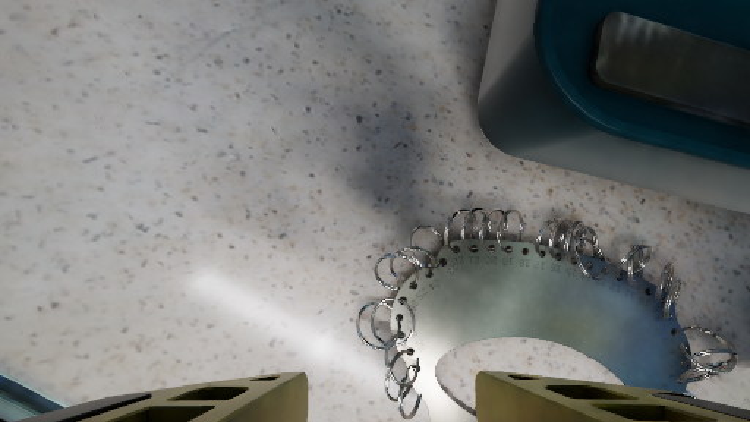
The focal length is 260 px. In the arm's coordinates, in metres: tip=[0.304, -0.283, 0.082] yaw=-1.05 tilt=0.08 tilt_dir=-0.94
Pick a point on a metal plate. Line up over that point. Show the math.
Metal plate: at (617, 340)
Going straight down, the gripper lands at: (372, 318)
Offset right in the image: about 0.132 m
Offset up in the image: about -0.015 m
Image right, in the arm's axes = (cos(yaw), sin(yaw)) = (cos(-1.05), sin(-1.05)) = (0.498, -0.867)
Image up, in the arm's axes = (-sin(yaw), cos(yaw)) = (0.867, 0.498)
Move = offset right * image right + offset up * image up = 0.132 * (0.498, -0.867) + (-0.015) * (0.867, 0.498) = (0.053, -0.122) m
New position = tip + move = (0.304, -0.283) + (0.053, -0.122) = (0.357, -0.405) m
Distance to move = sqrt(0.053^2 + (-0.122)^2) = 0.133 m
Lined up already (within 0.02 m)? 0.133 >= 0.02, so no
